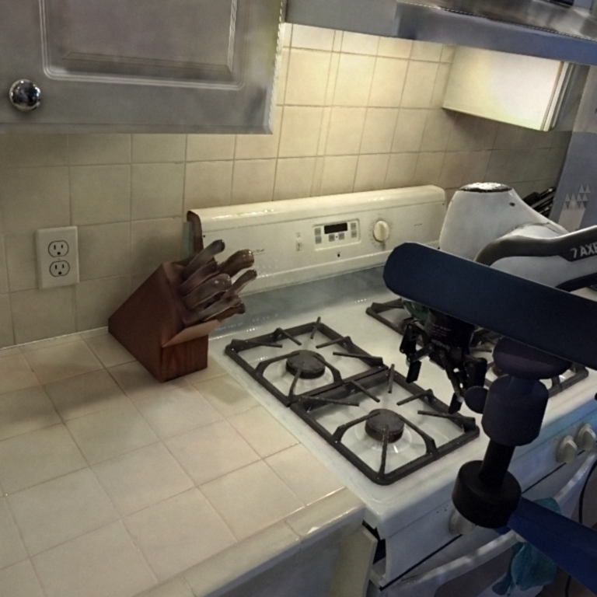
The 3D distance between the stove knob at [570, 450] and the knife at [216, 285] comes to 76 centimetres.
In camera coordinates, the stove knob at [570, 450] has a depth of 109 centimetres.
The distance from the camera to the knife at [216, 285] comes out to 84 centimetres.
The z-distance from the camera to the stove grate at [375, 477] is 87 centimetres.
